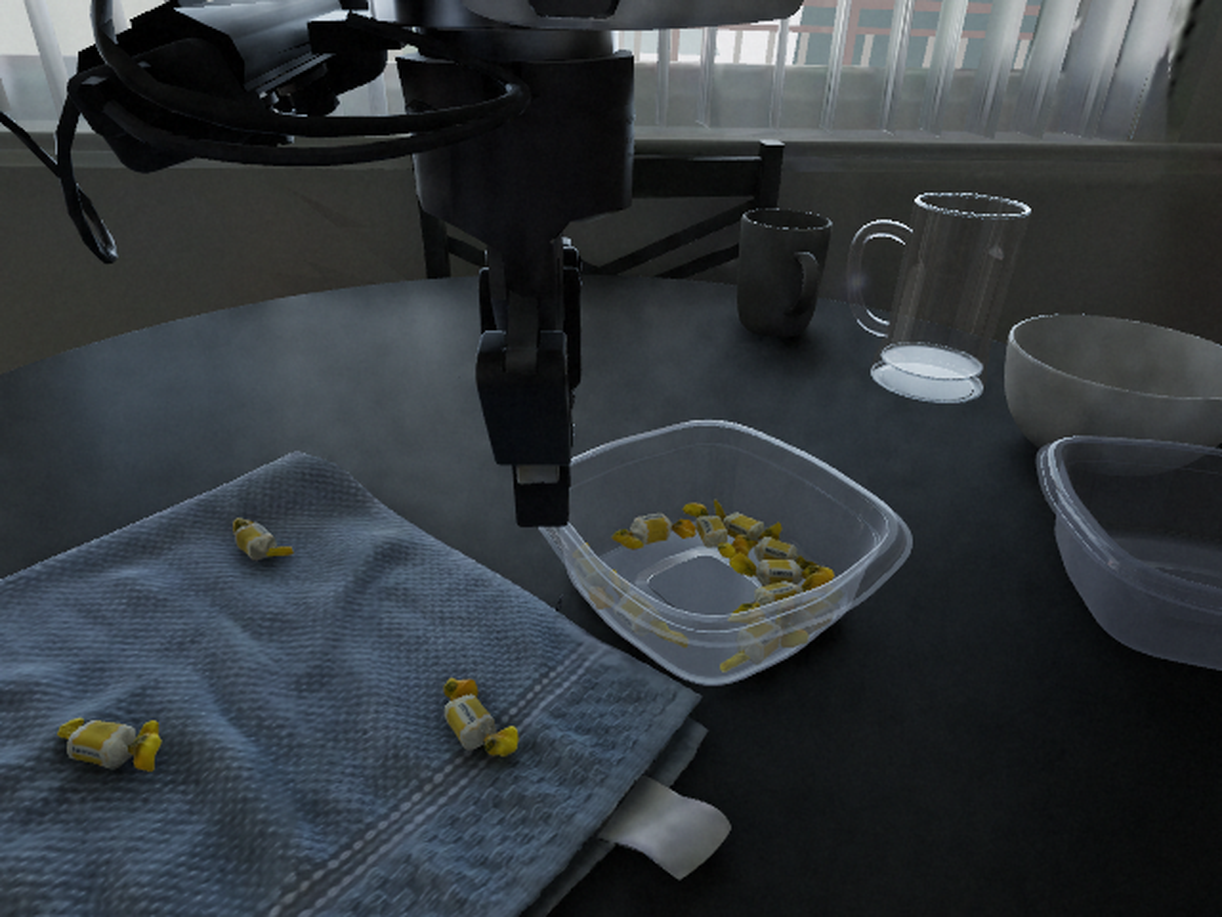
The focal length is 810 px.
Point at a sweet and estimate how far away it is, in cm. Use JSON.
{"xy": [466, 719], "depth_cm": 33.9}
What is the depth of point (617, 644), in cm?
41.0
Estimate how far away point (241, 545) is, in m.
0.45
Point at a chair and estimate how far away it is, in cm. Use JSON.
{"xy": [739, 170], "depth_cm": 101.9}
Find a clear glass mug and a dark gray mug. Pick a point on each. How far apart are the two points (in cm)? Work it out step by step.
Clear glass mug: pixel (936, 276), depth: about 64.1 cm
Dark gray mug: pixel (766, 247), depth: about 75.7 cm
Difference across the image: about 12.5 cm
Depth difference = 75.7 - 64.1 = 11.6 cm
Distance = sqrt(difference across the image^2 + depth difference^2) = sqrt(12.5^2 + 11.6^2) = 17.1 cm
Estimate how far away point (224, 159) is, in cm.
15.8
